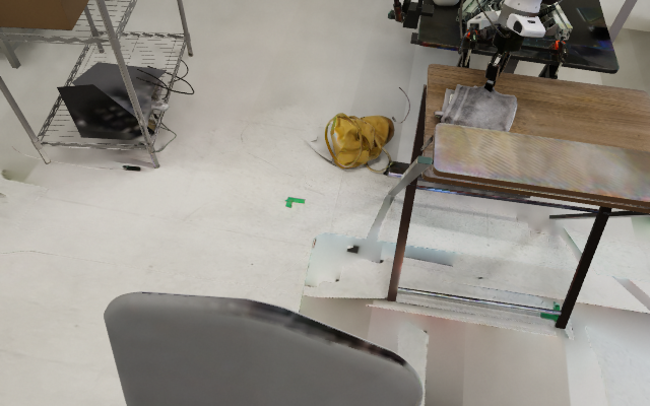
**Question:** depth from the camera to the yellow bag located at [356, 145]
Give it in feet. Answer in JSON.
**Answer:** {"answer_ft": 6.8}

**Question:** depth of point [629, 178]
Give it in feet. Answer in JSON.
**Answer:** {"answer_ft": 3.4}

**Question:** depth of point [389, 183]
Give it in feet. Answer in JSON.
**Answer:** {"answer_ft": 6.9}

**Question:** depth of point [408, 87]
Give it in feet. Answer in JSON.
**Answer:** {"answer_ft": 8.2}

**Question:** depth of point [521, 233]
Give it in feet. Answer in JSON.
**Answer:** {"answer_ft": 6.4}

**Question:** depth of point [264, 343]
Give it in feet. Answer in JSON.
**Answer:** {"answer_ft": 2.3}

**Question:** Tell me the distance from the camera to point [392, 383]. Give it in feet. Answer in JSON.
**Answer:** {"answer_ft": 2.1}

